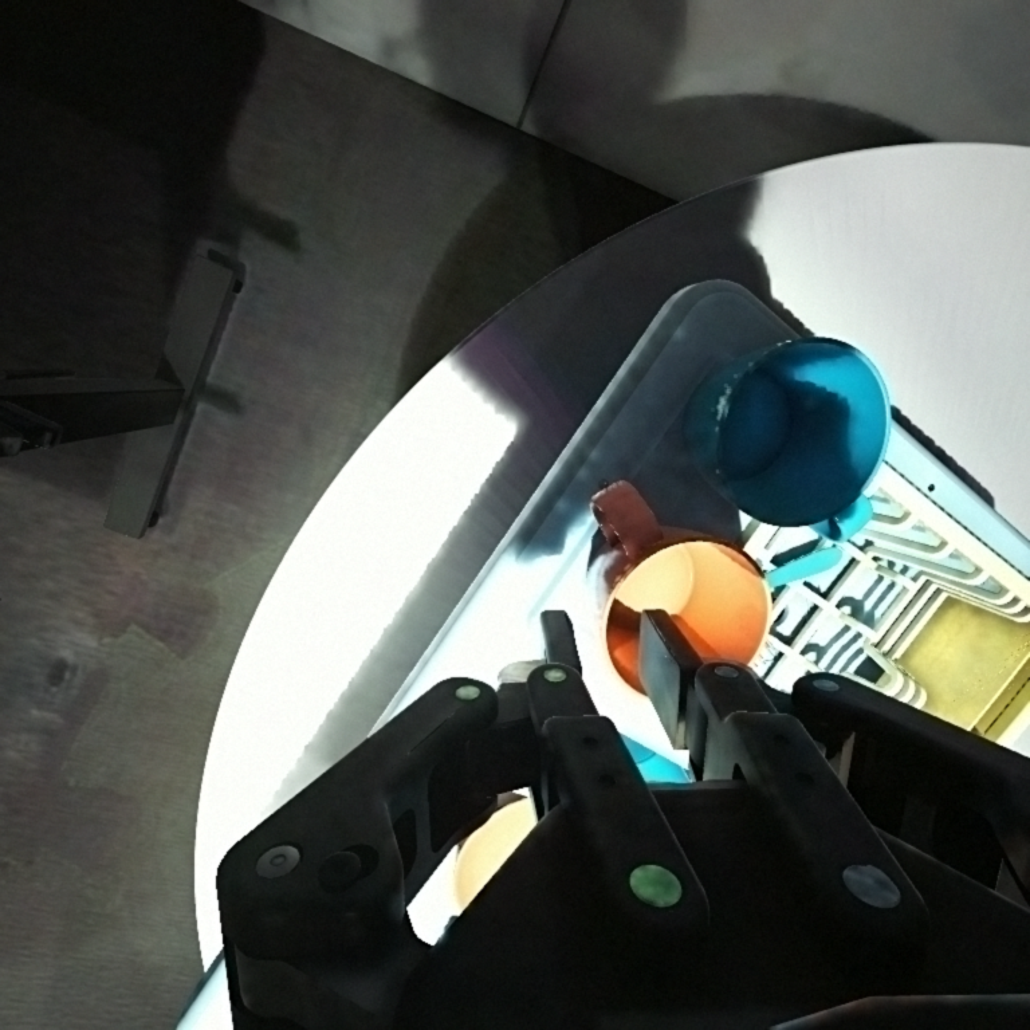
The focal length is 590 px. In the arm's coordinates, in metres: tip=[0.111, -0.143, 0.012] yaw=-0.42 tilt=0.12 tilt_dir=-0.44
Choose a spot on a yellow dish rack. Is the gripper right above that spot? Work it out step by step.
Yellow dish rack: pixel (979, 671)
Spot straight below the gripper: (558, 579)
Offset right in the picture ≈ 0.207 m
Offset up in the picture ≈ -0.058 m
Picture right, in the arm's axes = (cos(yaw), sin(yaw)) = (cos(-0.42), sin(-0.42)) = (0.913, -0.408)
Picture up, in the arm's axes = (-sin(yaw), cos(yaw)) = (0.408, 0.913)
Move = offset right * picture right + offset up * picture up = 0.207 * (0.913, -0.408) + (-0.058) * (0.408, 0.913) = (0.165, -0.137) m
Goal = tip + move = (0.111, -0.143) + (0.165, -0.137) = (0.276, -0.280) m
Length of the move = sqrt(0.165^2 + (-0.137)^2) = 0.214 m
Lined up (within 0.02 m)? 0.214 >= 0.02, so no
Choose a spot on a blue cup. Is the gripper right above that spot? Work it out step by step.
Blue cup: pixel (770, 445)
Spot straight below the gripper: (558, 579)
Offset right in the picture ≈ 0.081 m
Offset up in the picture ≈ 0.050 m
Picture right, in the arm's axes = (cos(yaw), sin(yaw)) = (cos(-0.42), sin(-0.42)) = (0.913, -0.408)
Picture up, in the arm's axes = (-sin(yaw), cos(yaw)) = (0.408, 0.913)
Move = offset right * picture right + offset up * picture up = 0.081 * (0.913, -0.408) + 0.050 * (0.408, 0.913) = (0.094, 0.013) m
Goal = tip + move = (0.111, -0.143) + (0.094, 0.013) = (0.205, -0.130) m
Length of the move = sqrt(0.094^2 + 0.013^2) = 0.095 m
Lined up (within 0.02 m)? 0.095 >= 0.02, so no
